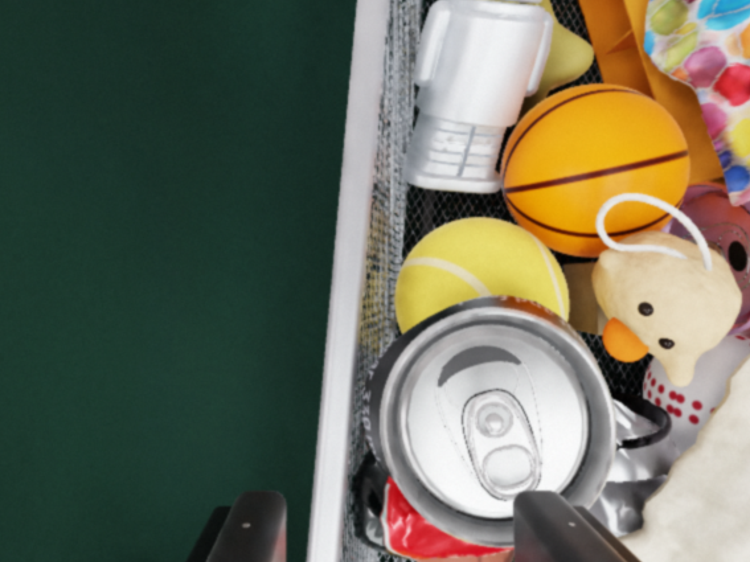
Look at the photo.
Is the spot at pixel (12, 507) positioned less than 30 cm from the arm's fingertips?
yes

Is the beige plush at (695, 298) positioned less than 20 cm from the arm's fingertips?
yes

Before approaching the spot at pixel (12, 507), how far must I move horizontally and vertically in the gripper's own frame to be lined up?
left by 14.6 cm, then down by 4.3 cm

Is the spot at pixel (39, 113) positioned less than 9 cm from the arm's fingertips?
no

